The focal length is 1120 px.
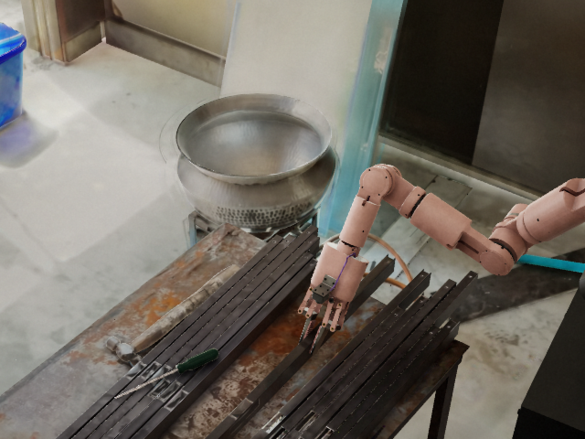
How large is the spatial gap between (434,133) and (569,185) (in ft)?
6.047

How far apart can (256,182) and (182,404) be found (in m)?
1.060

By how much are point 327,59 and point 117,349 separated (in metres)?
1.494

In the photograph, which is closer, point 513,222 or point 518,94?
point 513,222

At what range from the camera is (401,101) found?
12.115 feet

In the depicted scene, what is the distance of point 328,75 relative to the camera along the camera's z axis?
3.352m

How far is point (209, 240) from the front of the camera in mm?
2375

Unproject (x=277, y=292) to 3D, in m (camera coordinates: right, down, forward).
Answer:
(-0.030, 0.143, 2.211)

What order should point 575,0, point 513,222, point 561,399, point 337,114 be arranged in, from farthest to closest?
point 337,114
point 575,0
point 513,222
point 561,399

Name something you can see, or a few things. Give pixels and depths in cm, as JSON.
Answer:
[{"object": "long dark grey metal bar", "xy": [266, 392], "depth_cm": 200.4}, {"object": "large metal pot", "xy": [261, 145], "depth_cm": 336.8}]

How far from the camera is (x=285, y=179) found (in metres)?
2.991

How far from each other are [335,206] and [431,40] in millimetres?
597

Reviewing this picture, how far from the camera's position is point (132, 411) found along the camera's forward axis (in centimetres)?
196.9

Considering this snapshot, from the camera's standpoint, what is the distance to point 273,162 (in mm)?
3361

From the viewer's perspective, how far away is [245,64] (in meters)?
3.507

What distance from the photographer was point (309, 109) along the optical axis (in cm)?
321.6

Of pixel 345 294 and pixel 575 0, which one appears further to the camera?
pixel 575 0

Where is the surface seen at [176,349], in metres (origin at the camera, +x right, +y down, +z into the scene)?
(-0.214, 0.241, 2.083)
